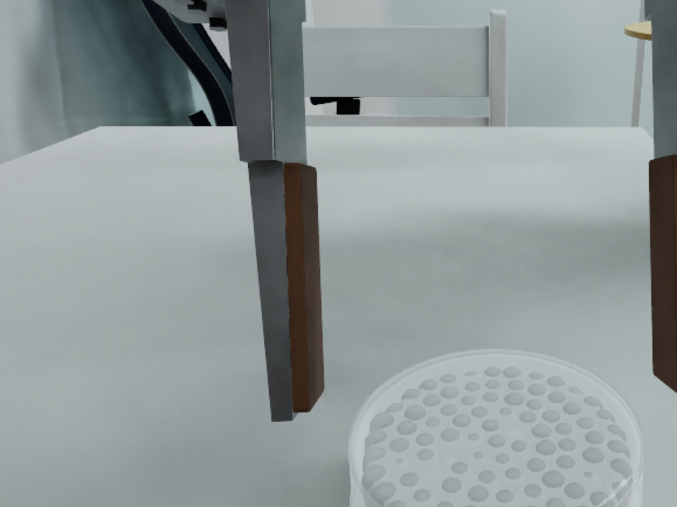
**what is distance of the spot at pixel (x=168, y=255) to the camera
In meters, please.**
0.430 m

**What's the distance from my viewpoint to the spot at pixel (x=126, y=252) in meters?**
0.440 m

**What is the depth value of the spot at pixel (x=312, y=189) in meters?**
0.132 m

